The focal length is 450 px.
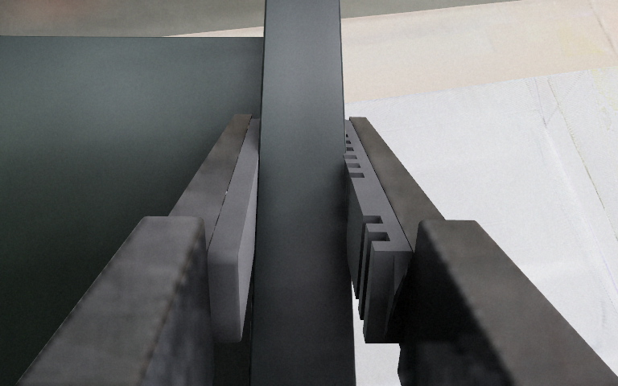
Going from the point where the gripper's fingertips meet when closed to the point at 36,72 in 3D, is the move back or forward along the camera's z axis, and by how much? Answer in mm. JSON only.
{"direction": "forward", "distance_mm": 18}

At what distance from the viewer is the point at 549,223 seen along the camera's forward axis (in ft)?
1.009

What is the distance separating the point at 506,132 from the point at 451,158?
50 millimetres

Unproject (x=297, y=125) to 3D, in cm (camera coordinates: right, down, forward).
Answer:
(-0.2, -1.1, 7.5)

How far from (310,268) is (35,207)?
0.071m

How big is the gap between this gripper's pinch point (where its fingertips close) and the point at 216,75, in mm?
36

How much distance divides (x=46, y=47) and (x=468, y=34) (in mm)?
357

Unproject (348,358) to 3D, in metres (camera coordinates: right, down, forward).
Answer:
(0.005, 0.022, 0.061)

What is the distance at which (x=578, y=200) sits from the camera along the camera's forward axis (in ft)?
1.035

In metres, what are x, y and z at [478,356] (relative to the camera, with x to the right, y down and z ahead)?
(0.011, 0.011, 0.030)

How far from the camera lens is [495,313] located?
0.100 ft

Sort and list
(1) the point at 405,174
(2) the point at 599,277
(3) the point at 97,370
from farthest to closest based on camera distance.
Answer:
1. (2) the point at 599,277
2. (1) the point at 405,174
3. (3) the point at 97,370

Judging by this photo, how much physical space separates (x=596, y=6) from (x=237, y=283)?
48.9 cm

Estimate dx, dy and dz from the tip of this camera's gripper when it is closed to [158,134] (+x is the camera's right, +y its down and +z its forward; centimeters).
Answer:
(-3.5, -0.4, 1.2)

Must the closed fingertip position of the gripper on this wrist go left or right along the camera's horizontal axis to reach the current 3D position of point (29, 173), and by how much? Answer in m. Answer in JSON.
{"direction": "left", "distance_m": 0.063}

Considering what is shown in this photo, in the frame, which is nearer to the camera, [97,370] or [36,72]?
[97,370]

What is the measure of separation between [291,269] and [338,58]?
0.130 feet

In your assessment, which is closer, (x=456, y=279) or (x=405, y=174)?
(x=456, y=279)

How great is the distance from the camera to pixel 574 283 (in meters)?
0.293

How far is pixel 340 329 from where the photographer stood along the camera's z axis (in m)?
0.062

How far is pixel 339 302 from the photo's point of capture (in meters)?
0.064

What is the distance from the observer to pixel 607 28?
1.320 feet

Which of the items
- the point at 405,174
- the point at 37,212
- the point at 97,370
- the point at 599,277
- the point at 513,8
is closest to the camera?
the point at 97,370

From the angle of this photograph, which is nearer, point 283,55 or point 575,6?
point 283,55

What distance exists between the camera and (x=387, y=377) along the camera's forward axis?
0.870ft

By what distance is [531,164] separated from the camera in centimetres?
32.4

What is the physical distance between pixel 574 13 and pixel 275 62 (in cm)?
43.2
